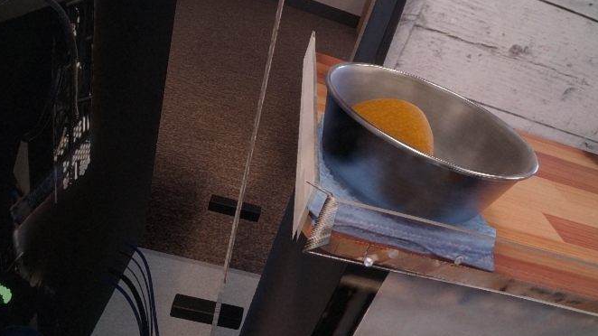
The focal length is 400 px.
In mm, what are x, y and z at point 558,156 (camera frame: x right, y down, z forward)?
(256, -11, 390)

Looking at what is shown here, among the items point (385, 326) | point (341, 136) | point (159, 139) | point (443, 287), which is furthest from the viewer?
point (159, 139)

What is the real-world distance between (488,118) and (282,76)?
1.66 metres

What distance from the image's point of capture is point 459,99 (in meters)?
0.26

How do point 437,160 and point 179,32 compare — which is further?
point 179,32

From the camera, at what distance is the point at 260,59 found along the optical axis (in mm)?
1946

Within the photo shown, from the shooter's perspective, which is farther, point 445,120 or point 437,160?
point 445,120

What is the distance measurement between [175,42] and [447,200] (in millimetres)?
1807

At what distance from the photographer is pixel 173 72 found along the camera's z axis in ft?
5.01

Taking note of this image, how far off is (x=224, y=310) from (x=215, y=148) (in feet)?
1.88

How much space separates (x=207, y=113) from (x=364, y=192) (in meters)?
1.22

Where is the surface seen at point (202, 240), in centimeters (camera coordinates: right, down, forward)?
(-20.8, 15.7, 87.8)

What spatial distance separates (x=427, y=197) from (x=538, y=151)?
273 mm

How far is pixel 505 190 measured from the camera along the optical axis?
0.18m

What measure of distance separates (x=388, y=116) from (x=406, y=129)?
1.2 cm

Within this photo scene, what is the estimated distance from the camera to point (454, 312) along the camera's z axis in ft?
0.78

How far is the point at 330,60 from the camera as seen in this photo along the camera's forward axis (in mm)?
423

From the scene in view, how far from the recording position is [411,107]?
9.27 inches

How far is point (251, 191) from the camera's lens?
107.3 centimetres

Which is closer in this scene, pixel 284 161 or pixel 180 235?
pixel 180 235

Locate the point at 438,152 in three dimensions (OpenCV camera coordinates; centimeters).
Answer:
(9.2, -1.0, 26.2)

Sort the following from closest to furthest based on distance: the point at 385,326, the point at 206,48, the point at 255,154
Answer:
the point at 385,326 → the point at 255,154 → the point at 206,48

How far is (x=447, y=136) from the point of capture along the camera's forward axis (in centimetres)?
26.0
